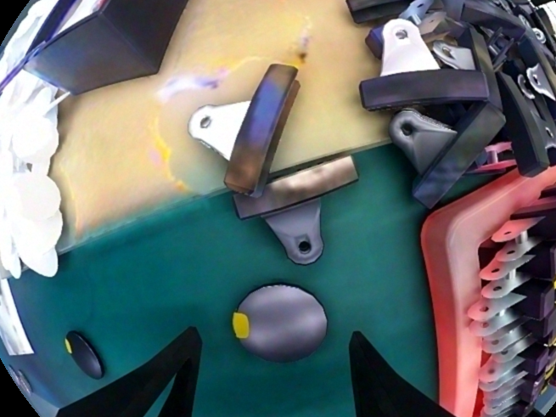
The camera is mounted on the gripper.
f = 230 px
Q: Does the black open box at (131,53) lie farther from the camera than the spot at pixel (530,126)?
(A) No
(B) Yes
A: (B)
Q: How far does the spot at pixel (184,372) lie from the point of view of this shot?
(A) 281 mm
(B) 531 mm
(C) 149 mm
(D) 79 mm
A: (D)
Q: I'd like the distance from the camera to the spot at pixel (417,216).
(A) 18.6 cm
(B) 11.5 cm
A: (B)
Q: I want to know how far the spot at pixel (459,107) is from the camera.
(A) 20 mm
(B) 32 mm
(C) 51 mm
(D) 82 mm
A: (D)
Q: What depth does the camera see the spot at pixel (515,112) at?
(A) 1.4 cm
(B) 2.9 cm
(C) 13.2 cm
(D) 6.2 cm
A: (D)
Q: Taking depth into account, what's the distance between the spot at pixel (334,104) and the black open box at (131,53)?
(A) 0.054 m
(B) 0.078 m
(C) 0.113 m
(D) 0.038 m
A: (C)
